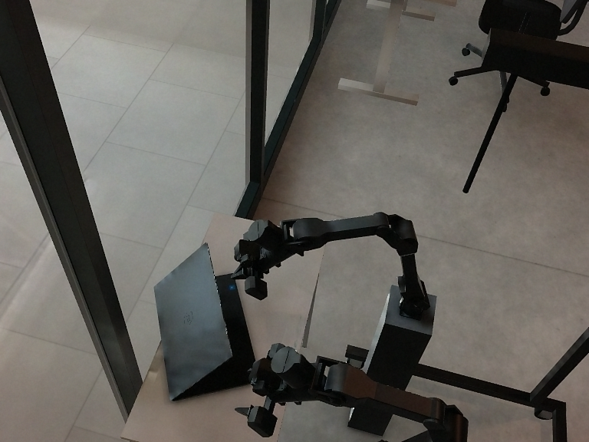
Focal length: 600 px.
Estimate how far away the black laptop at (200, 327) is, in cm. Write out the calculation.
True size ~ 38.9 cm
Edges: (185, 259), (215, 392)
Size in the image = sqrt((215 - 185)**2 + (392 - 259)**2) = 136 px
Depth = focal length * true size / size in the image = 600 * 38.9 / 136 = 171.6 cm
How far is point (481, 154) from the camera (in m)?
0.94
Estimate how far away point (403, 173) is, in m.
3.29
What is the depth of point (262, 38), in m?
2.36
